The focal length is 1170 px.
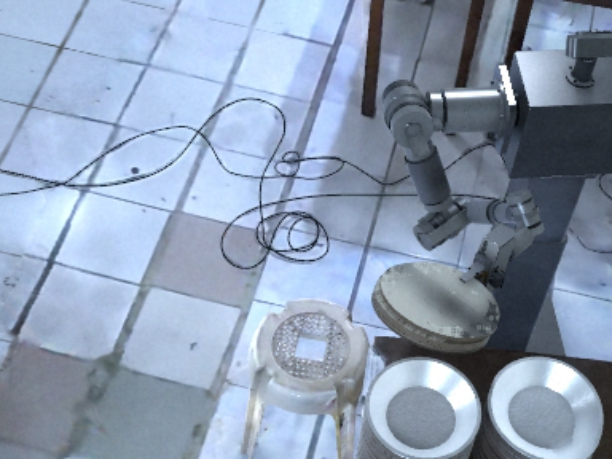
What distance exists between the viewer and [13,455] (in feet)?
11.132

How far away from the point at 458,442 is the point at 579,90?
33.52 inches

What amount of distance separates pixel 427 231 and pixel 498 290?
0.424 metres

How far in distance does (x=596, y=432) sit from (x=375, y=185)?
1.805m

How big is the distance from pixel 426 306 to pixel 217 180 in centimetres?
183.1

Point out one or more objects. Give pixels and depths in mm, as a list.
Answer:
- white plastic stool (325, 397): 3049 mm

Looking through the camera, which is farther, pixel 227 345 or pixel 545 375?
pixel 227 345

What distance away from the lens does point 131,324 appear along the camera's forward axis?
3.665 m

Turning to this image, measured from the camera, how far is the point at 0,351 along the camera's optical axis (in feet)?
11.779

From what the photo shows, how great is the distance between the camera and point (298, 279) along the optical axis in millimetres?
3788

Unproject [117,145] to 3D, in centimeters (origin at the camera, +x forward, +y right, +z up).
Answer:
(407.4, -65.5, 29.1)

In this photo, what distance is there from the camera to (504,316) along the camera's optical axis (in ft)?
10.756

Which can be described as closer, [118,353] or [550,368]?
[550,368]

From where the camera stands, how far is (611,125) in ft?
8.606

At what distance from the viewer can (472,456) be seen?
2573 millimetres

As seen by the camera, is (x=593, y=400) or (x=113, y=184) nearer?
(x=593, y=400)

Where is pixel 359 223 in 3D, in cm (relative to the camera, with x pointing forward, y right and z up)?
(393.0, 18.0, 1.9)

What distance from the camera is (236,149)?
409.9 cm
